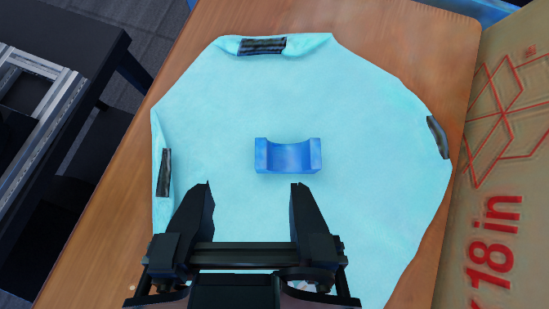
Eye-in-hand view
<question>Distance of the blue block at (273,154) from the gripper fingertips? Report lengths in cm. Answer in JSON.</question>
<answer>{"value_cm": 7.1}</answer>
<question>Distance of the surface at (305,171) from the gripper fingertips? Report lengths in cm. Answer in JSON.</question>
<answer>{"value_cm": 7.5}</answer>
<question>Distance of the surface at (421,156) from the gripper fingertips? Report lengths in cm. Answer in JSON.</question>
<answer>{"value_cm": 18.8}</answer>
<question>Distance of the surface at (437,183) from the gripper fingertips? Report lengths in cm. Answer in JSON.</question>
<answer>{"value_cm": 19.5}</answer>
